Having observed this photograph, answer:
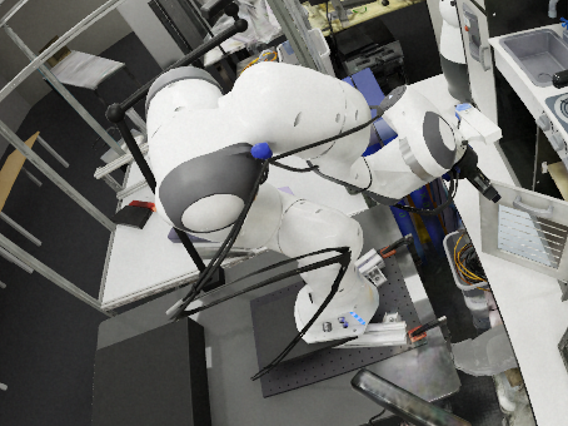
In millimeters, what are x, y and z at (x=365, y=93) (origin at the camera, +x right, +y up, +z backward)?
(350, 520, -1657)

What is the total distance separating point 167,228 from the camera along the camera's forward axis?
214.2 centimetres

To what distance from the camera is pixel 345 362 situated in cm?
93.8

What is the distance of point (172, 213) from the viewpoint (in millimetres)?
397

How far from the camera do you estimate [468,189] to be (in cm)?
132.5

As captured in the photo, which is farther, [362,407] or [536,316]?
[536,316]

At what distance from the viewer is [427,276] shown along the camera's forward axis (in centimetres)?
212.7

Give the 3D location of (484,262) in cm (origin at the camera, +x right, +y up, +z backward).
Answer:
(63.1, -14.9, -114.3)

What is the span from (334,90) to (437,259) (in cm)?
194.3

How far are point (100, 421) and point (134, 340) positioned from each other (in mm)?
293

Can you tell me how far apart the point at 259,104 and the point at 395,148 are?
32.2cm

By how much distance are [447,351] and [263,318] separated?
488 millimetres

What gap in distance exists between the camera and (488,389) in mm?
1618

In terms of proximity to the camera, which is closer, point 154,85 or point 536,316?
point 154,85

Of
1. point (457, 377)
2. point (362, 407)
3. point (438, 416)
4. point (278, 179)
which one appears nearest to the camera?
point (438, 416)

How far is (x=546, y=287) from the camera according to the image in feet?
3.287

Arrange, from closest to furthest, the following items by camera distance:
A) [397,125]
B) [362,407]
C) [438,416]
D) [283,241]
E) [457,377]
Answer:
[438,416]
[397,125]
[283,241]
[457,377]
[362,407]

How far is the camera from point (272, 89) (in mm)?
399

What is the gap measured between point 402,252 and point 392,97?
1.725 feet

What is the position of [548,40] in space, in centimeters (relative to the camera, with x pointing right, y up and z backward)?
(75.6, 51.4, -91.1)

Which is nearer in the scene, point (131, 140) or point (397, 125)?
point (397, 125)

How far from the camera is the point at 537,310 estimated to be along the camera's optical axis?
0.978 m

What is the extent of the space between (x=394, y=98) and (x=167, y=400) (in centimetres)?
94.8
